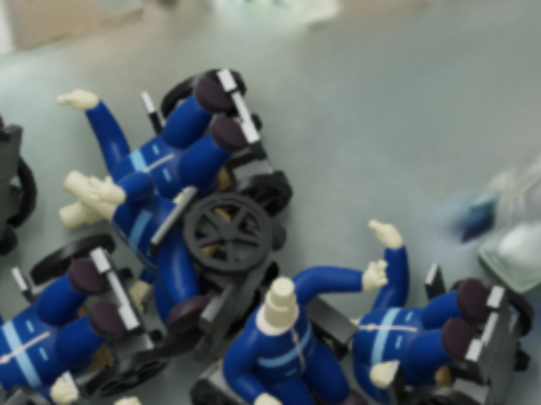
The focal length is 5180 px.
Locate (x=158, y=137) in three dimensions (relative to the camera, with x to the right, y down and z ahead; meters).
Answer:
(-0.032, -0.018, 1.480)

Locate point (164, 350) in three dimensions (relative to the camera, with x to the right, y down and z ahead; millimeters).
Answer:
(-30, 41, 1445)

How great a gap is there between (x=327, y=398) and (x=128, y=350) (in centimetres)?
5.7

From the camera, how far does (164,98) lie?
148.6cm

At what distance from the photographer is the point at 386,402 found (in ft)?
4.767

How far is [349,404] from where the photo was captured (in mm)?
1447

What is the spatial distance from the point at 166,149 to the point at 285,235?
0.047 meters

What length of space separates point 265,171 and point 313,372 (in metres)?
0.068

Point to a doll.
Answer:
(98, 312)

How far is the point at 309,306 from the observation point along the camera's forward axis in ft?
4.741

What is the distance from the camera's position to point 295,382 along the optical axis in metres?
1.435

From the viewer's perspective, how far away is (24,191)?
1.472 m

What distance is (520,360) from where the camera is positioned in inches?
57.65

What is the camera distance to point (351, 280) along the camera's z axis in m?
1.432
